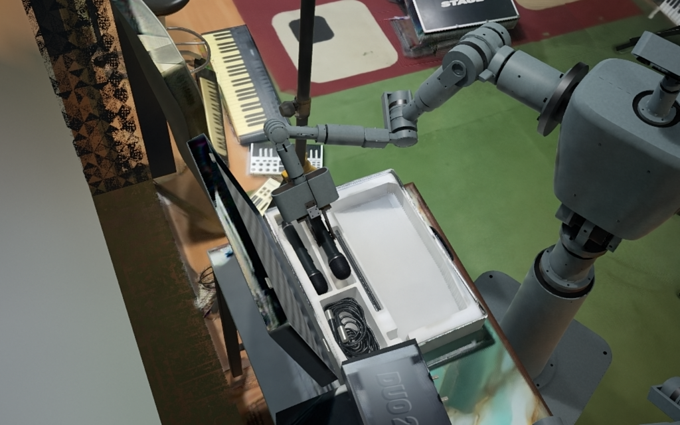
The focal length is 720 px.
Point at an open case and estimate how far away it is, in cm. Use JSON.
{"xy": [247, 243], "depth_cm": 143.8}
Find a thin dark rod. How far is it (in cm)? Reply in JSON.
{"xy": [340, 238], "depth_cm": 192.6}
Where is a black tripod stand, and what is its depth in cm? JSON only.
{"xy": [304, 76], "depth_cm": 204.0}
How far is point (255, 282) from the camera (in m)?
1.39
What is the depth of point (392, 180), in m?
2.04
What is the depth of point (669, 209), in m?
1.39
